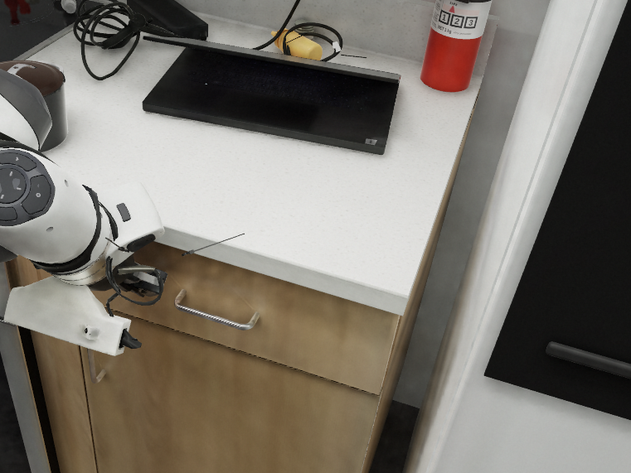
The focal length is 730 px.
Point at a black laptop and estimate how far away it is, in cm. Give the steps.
Position in the image: (277, 79)
Opposite edges: (163, 75), (392, 115)
Size in the image = √((392 − 163)² + (115 − 75)²) = 232 px
Actual size ≈ 35.6 cm
Distance = focal length × actual size / size in the image = 730 × 35.6 / 232 = 112.0 cm
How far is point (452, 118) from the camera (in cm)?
112.9
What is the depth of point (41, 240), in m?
0.64
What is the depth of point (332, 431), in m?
1.02
